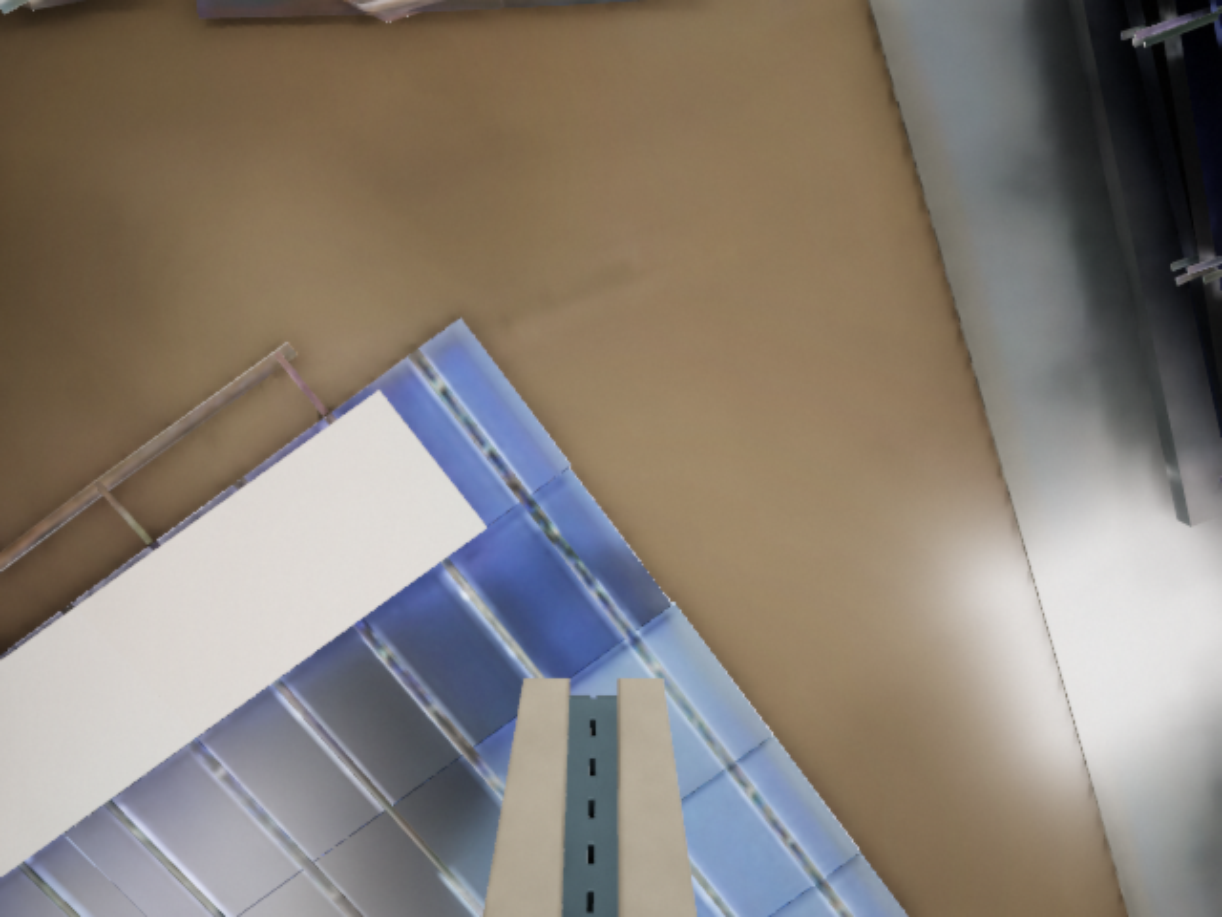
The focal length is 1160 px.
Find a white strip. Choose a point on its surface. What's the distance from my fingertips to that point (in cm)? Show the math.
Where the fingertips would meet: at (594, 768), depth ~ 11.2 cm
White strip: at (195, 604), depth ~ 19.3 cm
Forward = object depth - fingertip depth = 19.3 - 11.2 = 8.1 cm
Right of the fingertips ~ -6.8 cm
Down from the fingertips ~ -0.6 cm
Distance = sqrt(forward**2 + right**2 + down**2) = sqrt(8.1**2 + (-6.8)**2 + (-0.6)**2) = 10.6 cm
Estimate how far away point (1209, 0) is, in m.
0.171
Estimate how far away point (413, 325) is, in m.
0.191
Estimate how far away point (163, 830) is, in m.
0.204
